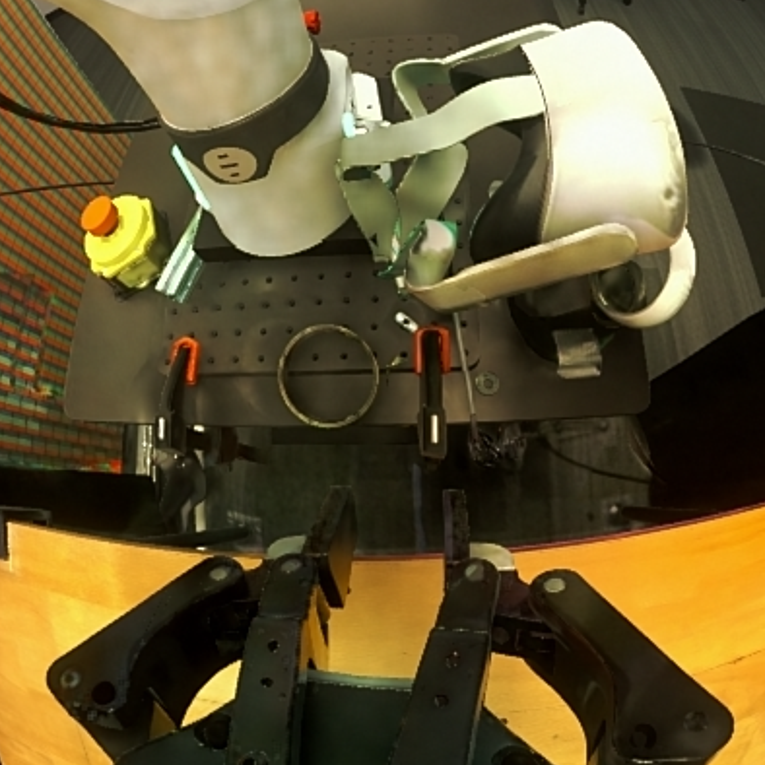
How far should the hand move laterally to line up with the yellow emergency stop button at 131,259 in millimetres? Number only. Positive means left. 297
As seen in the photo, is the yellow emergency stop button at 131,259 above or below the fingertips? Above
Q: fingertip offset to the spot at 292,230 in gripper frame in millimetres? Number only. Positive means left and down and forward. [105, -95, 220]
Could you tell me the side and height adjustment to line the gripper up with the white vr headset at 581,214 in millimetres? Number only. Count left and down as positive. [-82, -100]
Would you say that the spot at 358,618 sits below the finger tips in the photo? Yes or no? Yes
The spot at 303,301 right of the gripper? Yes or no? No
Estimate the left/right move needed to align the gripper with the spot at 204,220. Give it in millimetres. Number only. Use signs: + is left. 205
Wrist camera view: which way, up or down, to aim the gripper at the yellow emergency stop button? up
